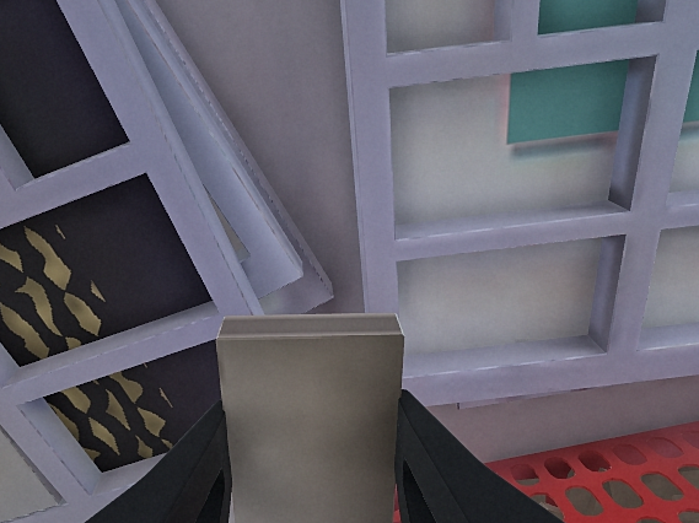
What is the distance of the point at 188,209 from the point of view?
15.7cm

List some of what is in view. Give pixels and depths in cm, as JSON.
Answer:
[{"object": "beige tile", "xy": [331, 447], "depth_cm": 10.5}, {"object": "red basket", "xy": [629, 458], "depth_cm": 28.4}]

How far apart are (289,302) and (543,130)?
0.122 metres

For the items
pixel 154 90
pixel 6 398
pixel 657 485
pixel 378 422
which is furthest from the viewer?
pixel 657 485

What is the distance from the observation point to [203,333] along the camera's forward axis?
0.177 metres

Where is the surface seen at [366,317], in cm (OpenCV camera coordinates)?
(0.4, 1.2, 10.3)

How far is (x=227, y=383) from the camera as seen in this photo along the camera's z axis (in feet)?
0.320

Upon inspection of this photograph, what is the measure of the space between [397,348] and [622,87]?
5.88 inches

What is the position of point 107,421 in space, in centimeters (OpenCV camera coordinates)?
(-10.7, 7.1, 20.6)

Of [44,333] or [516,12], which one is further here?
[44,333]

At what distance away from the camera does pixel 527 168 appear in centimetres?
19.4

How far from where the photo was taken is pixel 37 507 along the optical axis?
20.4 cm

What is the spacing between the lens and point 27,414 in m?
0.186

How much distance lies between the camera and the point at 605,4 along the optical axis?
0.565 ft

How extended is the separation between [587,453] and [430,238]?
0.180m

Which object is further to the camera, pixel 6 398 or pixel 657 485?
pixel 657 485

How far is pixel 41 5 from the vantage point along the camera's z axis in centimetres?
13.9

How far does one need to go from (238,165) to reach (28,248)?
3.26 inches
